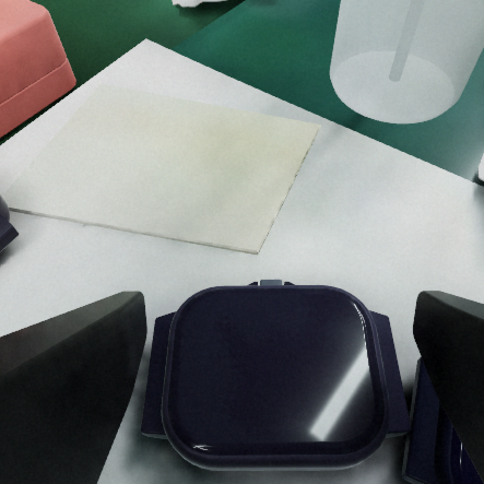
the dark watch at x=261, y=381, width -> ~6.1cm
